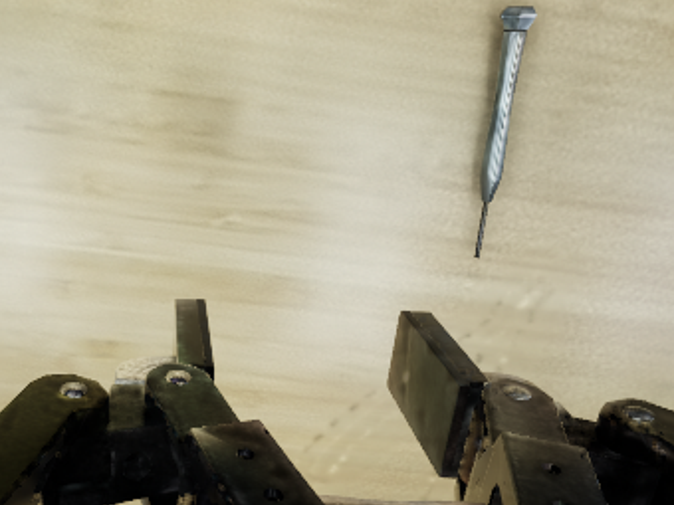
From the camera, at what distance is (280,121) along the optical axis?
0.25 metres

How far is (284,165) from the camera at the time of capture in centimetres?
26.0

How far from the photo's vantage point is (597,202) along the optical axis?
0.980ft

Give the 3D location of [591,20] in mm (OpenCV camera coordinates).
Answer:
(84, -80, 274)

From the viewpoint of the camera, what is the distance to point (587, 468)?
108mm

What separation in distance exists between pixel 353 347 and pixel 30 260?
5.28 inches

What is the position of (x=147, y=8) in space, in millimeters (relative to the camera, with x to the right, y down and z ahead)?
(-65, -83, 230)

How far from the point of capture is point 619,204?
0.30 meters

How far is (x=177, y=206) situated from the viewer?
0.25m

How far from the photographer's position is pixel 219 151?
0.825 ft

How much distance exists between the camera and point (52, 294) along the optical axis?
250mm

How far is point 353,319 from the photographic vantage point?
28.7cm

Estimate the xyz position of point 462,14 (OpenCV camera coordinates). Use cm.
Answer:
(4.0, -8.2, 26.1)
